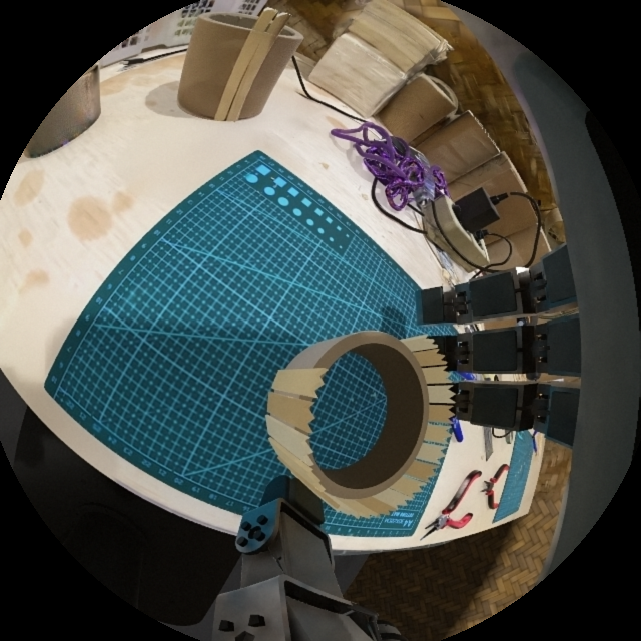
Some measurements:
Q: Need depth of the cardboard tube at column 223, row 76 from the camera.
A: The cardboard tube at column 223, row 76 sits 9.9 cm from the camera.
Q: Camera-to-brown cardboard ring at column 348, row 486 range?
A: Seen from the camera, the brown cardboard ring at column 348, row 486 lies at a depth of 9.7 cm.
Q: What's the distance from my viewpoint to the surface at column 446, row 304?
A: The surface at column 446, row 304 sits 14.6 cm from the camera.
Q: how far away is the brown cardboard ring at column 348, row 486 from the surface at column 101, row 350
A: The actual distance between the surface at column 101, row 350 and the brown cardboard ring at column 348, row 486 is close to 14.2 cm.
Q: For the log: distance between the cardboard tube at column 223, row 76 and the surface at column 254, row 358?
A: Measured in 3D, the distance from the cardboard tube at column 223, row 76 to the surface at column 254, row 358 is 21.3 cm.
